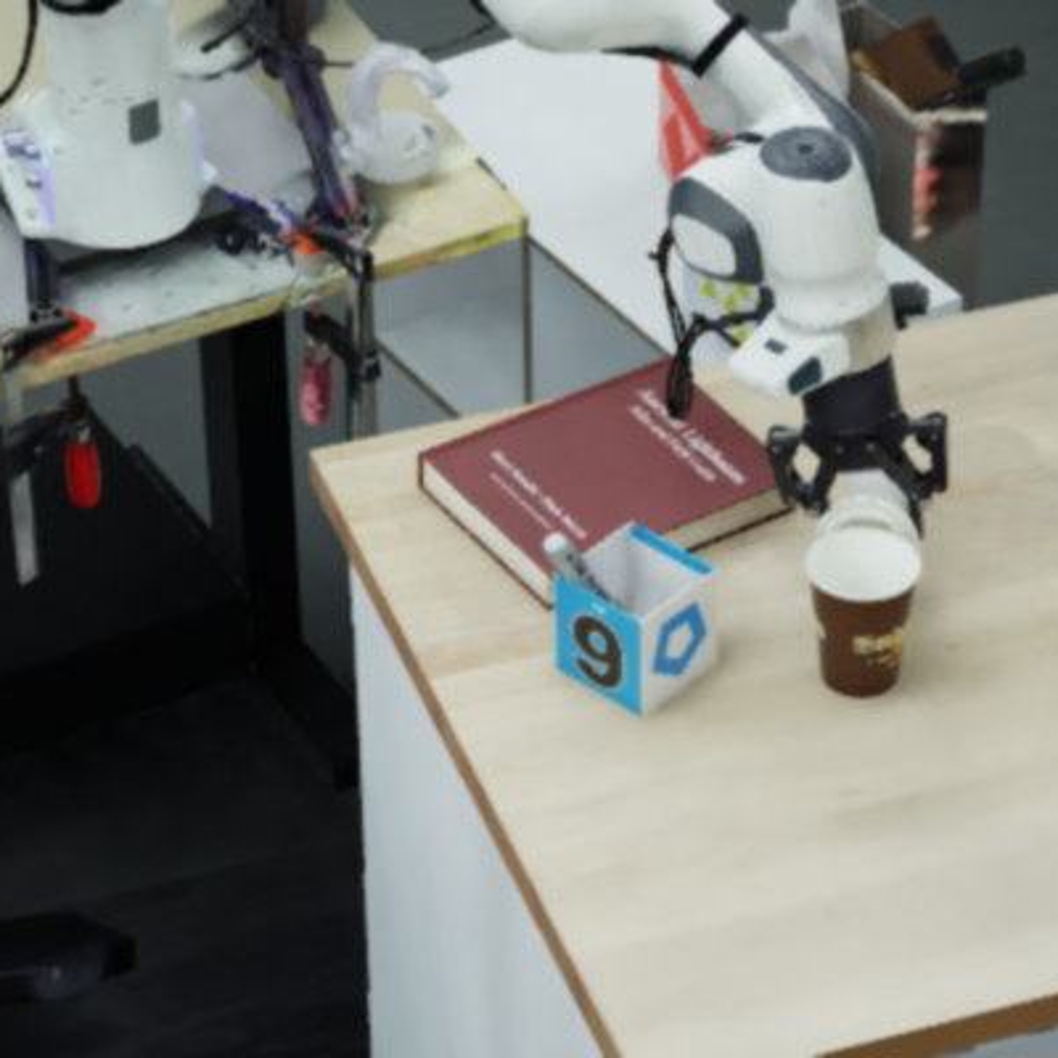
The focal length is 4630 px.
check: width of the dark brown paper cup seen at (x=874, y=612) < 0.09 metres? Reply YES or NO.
YES
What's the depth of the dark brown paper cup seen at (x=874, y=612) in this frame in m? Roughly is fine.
It's 3.5 metres away.
